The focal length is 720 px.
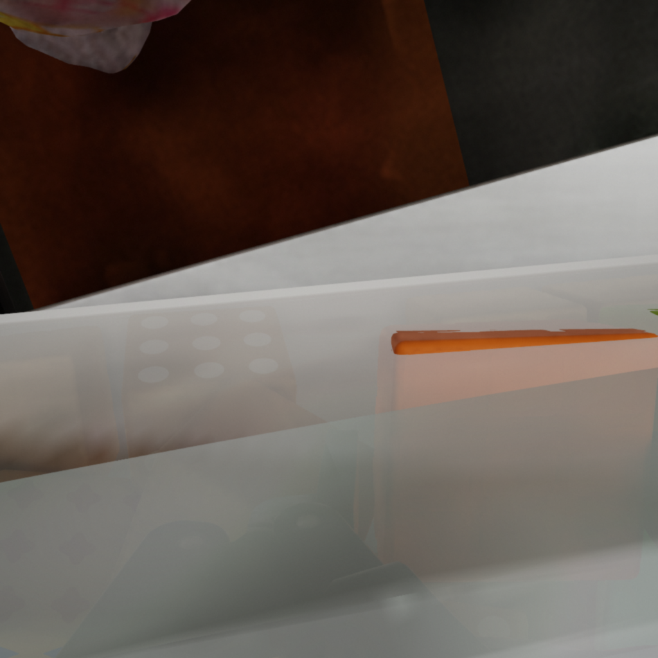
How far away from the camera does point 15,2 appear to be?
0.921 feet

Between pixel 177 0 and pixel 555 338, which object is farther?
pixel 177 0

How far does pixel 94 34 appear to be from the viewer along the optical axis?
33.3 centimetres

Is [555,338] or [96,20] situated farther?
[96,20]

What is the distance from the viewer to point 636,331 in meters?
0.154

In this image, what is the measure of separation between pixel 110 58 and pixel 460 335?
0.927 ft

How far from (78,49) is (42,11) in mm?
49

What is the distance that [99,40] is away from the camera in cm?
34.2

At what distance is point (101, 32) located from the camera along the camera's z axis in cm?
33.6

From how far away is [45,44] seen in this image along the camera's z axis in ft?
1.117

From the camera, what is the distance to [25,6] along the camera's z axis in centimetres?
28.5

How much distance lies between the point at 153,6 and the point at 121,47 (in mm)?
71

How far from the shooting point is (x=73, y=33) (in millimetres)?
316

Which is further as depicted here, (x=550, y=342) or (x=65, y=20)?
(x=65, y=20)

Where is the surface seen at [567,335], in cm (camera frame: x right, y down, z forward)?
(5.1, 0.1, 15.3)

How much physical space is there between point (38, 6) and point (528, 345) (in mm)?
246

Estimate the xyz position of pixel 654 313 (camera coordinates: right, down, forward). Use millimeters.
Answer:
(80, -4, 176)
